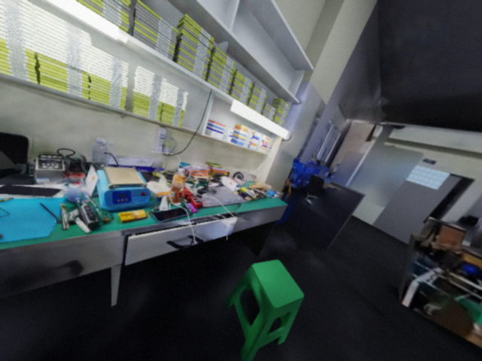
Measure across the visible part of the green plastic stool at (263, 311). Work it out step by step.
Physical span: about 52.8 cm
Edge pixels: (243, 276), (281, 342)
Span in pixels = sqrt((281 - 243)^2 + (342 - 276)^2) = 76 px
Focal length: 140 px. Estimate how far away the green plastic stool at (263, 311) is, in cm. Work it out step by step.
Depth = focal length * physical span / span in pixels = 140 * 52.8 / 76 = 97.3 cm
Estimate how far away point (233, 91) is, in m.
0.97
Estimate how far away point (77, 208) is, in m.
0.56
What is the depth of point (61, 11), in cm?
55.2
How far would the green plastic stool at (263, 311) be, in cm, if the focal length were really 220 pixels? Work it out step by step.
Depth = focal length * physical span / span in pixels = 220 * 52.8 / 76 = 152.8 cm
